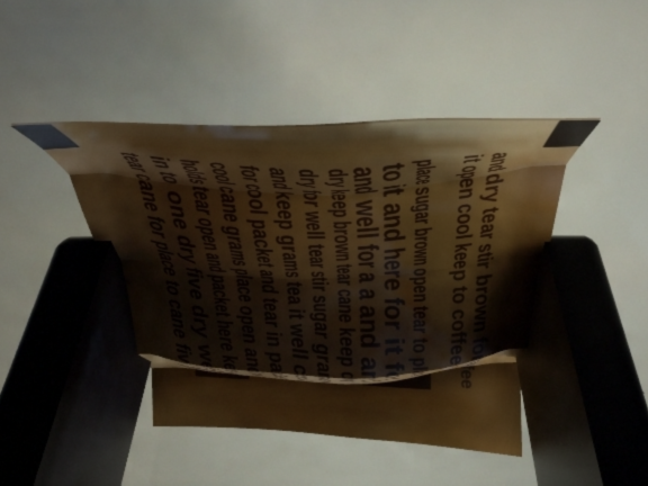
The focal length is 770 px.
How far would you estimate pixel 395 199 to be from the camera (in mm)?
77

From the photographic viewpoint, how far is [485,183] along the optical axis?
7.7cm

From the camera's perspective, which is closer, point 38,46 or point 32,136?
point 32,136

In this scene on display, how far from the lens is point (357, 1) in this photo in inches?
5.94

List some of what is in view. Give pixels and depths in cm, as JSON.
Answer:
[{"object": "brown packet", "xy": [334, 263], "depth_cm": 8.3}]

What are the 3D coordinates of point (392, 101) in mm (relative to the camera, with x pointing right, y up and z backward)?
(15, 31, -168)

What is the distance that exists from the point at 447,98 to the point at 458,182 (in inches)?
3.72

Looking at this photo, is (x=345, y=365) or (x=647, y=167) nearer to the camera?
(x=345, y=365)

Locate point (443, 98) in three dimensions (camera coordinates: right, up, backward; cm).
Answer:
(2.6, 3.2, -16.7)

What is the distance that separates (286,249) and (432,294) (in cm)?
1.8

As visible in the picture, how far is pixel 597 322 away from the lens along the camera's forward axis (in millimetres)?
76

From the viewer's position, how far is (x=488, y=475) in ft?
0.96

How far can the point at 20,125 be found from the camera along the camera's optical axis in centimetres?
6.7

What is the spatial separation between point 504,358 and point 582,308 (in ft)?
0.08

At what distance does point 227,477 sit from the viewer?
299 millimetres

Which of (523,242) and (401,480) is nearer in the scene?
(523,242)

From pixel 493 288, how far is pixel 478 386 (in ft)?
0.08

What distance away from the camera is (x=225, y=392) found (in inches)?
4.28
